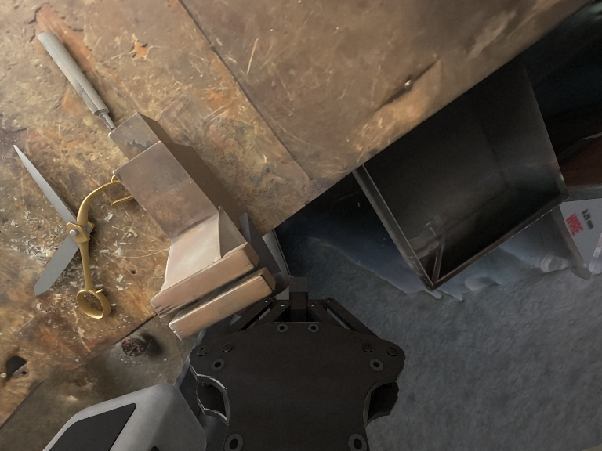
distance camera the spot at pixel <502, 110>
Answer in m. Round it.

approx. 0.44 m

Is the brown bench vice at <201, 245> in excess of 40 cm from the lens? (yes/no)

no

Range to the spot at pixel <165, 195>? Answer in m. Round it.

approx. 0.25 m

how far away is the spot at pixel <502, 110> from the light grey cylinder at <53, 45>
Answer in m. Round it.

approx. 0.71 m

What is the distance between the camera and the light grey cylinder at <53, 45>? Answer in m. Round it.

approx. 0.26 m

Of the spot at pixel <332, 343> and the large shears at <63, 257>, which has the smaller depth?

the spot at pixel <332, 343>

